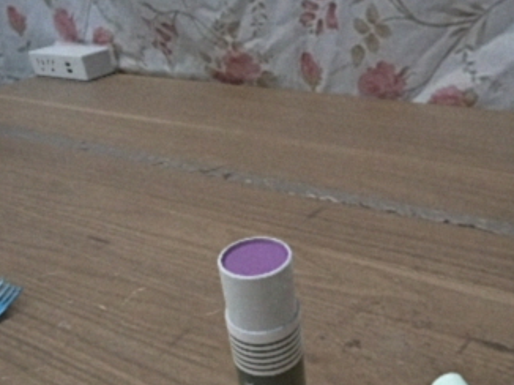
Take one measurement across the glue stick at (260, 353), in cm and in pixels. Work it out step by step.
Real size ≈ 2.5 cm
Endpoints: (233, 357), (302, 347)
Size in pixels = sqrt((302 - 233)^2 + (357 - 347)^2) = 70 px
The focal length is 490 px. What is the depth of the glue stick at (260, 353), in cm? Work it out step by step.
Distance = focal length * real size / size in pixels = 490 * 2.5 / 70 = 17.5 cm
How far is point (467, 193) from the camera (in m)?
0.397
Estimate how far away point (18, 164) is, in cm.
52.2
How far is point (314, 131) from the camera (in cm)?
54.0
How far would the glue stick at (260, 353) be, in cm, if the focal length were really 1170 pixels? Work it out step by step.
Distance = focal length * real size / size in pixels = 1170 * 2.5 / 70 = 41.8 cm
